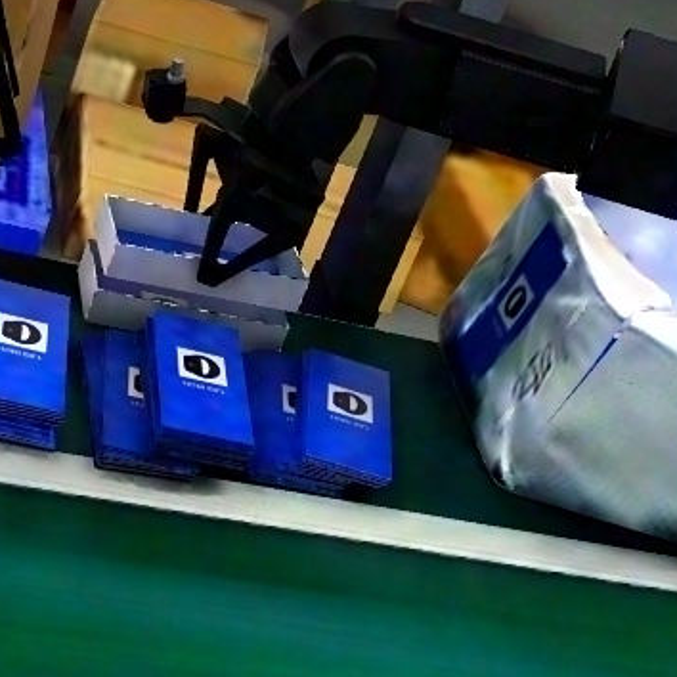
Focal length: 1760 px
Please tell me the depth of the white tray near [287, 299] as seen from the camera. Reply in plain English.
I'd say 1.27 m.
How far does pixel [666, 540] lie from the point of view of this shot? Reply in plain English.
It's 1.28 m away.
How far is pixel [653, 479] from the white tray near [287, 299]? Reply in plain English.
It comes to 0.29 m.
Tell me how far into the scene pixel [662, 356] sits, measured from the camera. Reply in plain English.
It's about 1.19 m away.
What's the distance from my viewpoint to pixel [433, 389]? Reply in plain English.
It's about 1.34 m away.
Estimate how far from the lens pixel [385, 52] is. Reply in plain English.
Roughly 1.18 m.
